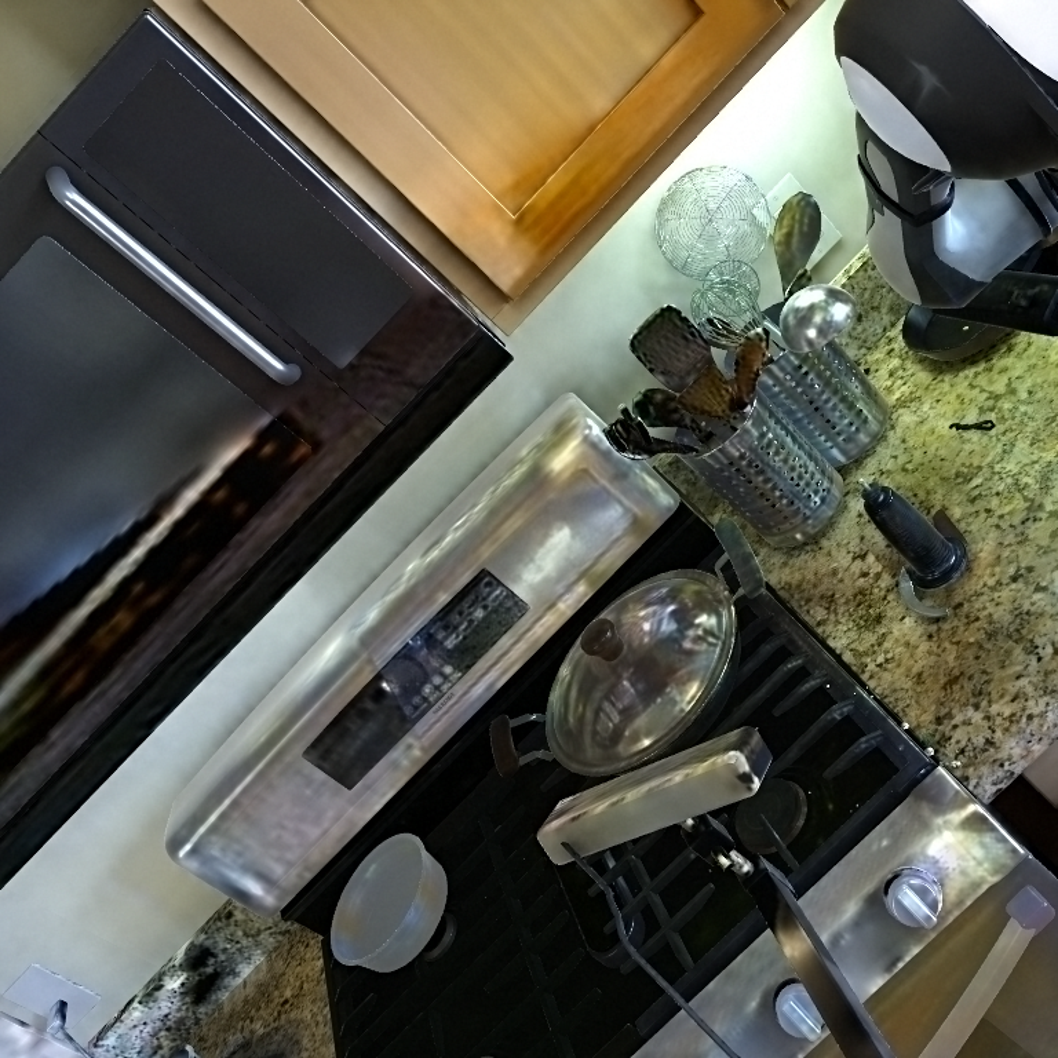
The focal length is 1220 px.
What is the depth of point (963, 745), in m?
1.12
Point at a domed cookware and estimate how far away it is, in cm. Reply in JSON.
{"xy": [652, 663], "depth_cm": 130.7}
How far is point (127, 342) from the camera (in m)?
1.01
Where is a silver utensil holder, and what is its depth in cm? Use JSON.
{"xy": [810, 509], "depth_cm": 143.3}
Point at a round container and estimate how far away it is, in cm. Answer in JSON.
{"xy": [372, 933], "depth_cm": 153.5}
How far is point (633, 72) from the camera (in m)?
1.11
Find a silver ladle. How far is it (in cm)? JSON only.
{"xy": [818, 317], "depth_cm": 130.2}
